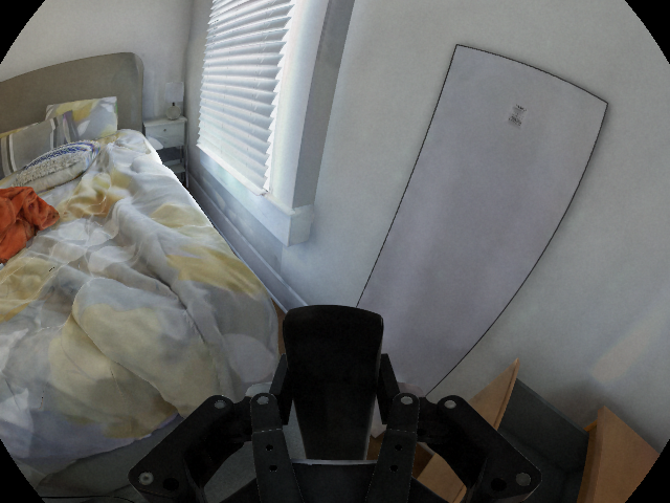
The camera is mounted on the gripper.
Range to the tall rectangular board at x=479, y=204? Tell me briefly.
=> The z-distance from the camera to the tall rectangular board at x=479, y=204 is 48.4 cm.
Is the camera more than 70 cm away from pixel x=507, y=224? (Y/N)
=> N.
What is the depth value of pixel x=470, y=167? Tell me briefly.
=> The depth of pixel x=470, y=167 is 47.8 cm.
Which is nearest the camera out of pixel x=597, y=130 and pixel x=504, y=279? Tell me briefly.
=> Between pixel x=597, y=130 and pixel x=504, y=279, the lens is nearest to pixel x=597, y=130.
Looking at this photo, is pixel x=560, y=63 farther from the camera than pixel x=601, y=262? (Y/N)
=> N.
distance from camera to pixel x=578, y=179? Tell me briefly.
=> Along the camera's viewing axis, pixel x=578, y=179 is 32.6 cm out.
